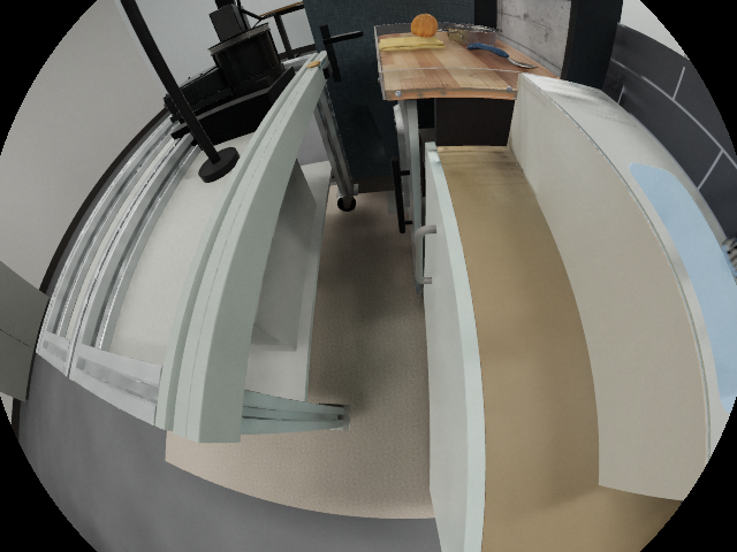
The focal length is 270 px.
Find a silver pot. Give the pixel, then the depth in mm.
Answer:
[470,32], 280 mm

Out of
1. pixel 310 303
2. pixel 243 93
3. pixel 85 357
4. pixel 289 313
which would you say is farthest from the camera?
pixel 310 303

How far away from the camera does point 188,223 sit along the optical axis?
0.248 m

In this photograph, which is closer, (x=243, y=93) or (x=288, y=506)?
(x=243, y=93)

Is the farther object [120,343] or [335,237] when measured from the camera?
[335,237]

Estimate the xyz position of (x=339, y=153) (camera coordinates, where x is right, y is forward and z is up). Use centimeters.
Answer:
(-7.6, 64.0, 31.8)

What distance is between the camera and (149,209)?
0.857 ft

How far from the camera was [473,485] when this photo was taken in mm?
120

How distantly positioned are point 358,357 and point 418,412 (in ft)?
0.627

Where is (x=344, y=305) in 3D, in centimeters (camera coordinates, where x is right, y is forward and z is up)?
(-6.1, 68.7, -7.6)

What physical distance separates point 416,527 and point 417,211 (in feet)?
2.105

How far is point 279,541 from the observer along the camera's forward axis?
391 millimetres

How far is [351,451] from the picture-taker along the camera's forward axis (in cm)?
50.3

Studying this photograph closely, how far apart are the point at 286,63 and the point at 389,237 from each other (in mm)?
540

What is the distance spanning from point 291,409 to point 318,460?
0.354 metres

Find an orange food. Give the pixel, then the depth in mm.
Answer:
(427,25), 303 mm

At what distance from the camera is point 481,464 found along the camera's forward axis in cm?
12.7

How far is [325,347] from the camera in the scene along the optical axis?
25.07 inches

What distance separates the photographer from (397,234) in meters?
0.773

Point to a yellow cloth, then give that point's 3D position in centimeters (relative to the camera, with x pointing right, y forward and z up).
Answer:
(408,44), at (6.0, 29.5, 35.2)
